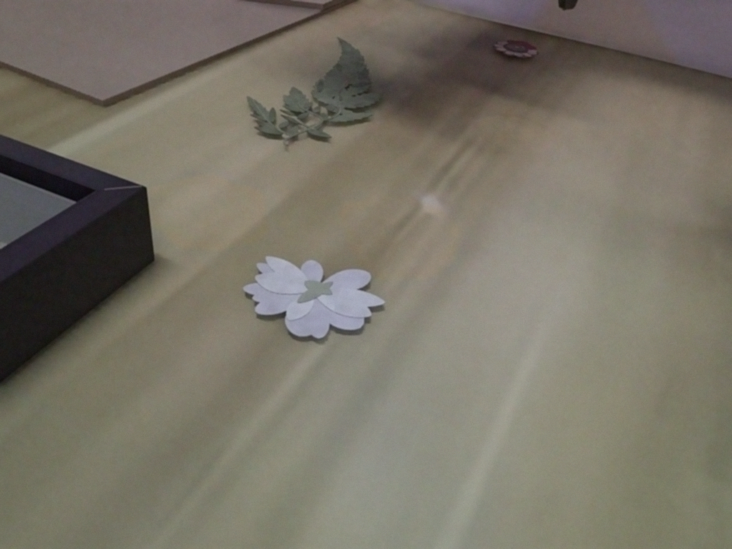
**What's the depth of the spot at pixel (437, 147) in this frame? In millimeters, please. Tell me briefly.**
Along the camera's viewing axis, the spot at pixel (437, 147) is 254mm out.

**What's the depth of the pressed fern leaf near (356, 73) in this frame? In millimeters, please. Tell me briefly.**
Along the camera's viewing axis, the pressed fern leaf near (356, 73) is 298mm out.

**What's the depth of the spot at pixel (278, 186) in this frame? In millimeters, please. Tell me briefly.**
Along the camera's viewing axis, the spot at pixel (278, 186) is 219mm out.

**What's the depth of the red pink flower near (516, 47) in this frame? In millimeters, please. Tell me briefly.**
Along the camera's viewing axis, the red pink flower near (516, 47) is 347mm out.

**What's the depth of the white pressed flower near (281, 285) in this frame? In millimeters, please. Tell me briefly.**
Along the camera's viewing axis, the white pressed flower near (281, 285) is 176mm out.

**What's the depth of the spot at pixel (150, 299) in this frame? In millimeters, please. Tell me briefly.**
Along the camera's viewing axis, the spot at pixel (150, 299) is 170mm out.

